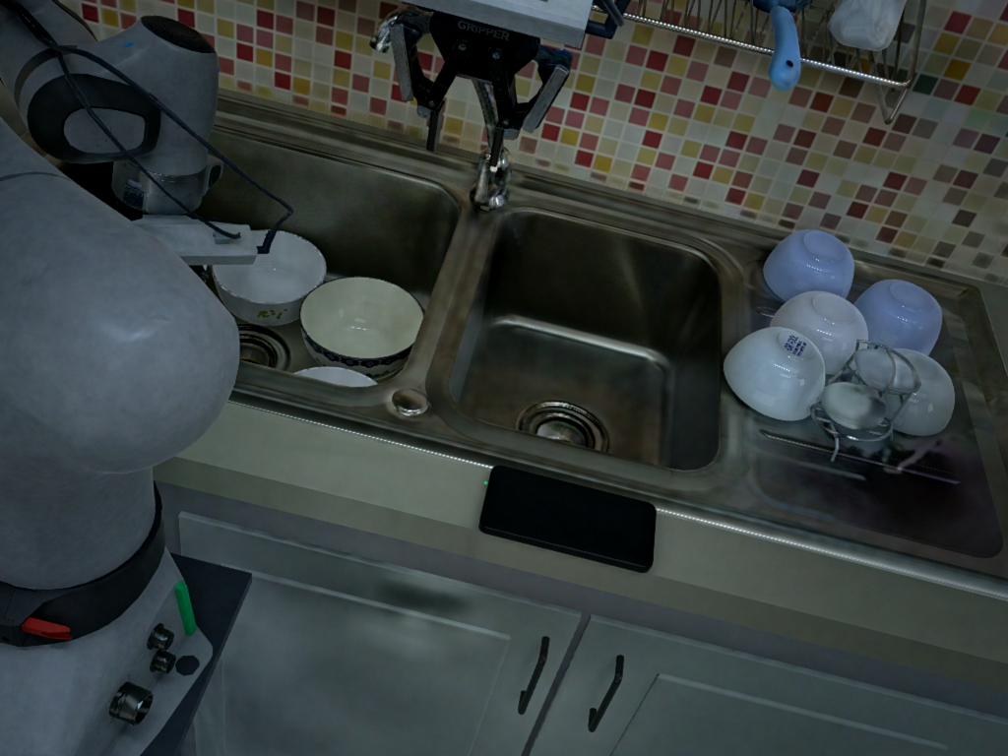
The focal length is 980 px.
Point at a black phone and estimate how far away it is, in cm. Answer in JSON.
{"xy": [574, 506], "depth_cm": 87.2}
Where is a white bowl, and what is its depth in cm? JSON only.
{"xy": [780, 380], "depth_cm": 101.0}
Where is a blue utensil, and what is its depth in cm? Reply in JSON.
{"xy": [787, 71], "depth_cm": 86.2}
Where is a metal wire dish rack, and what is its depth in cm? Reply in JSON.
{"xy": [910, 77], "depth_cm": 90.5}
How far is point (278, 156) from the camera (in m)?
1.229
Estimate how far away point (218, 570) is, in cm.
75.7
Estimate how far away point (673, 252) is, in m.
1.228
